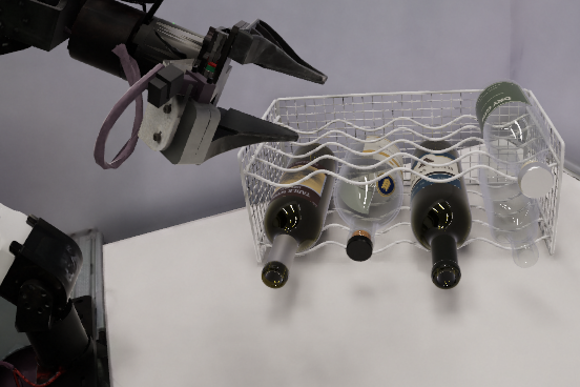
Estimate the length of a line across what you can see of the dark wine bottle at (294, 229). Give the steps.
Actual size: about 7.1 cm
Edge pixels: (263, 221), (320, 236)
Size in pixels = sqrt((320 - 263)^2 + (236 - 221)^2) = 59 px
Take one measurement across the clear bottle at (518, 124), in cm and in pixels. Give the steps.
Actual size: about 7.1 cm
Edge pixels: (484, 139), (541, 116)
Size in pixels = sqrt((541 - 484)^2 + (139 - 116)^2) = 61 px
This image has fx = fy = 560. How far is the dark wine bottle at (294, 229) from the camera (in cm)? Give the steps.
Distance from the camera = focal length * actual size / size in pixels = 560 * 7.1 / 59 = 67.4 cm
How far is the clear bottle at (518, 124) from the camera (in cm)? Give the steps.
Distance from the camera = focal length * actual size / size in pixels = 560 * 7.1 / 61 = 65.2 cm
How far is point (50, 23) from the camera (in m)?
0.359
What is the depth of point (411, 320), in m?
0.583
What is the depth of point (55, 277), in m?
0.459
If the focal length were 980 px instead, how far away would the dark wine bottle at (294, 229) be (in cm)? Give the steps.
Distance from the camera = focal length * actual size / size in pixels = 980 * 7.1 / 59 = 117.9 cm
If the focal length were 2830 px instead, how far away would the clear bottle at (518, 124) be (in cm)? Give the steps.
Distance from the camera = focal length * actual size / size in pixels = 2830 * 7.1 / 61 = 329.4 cm
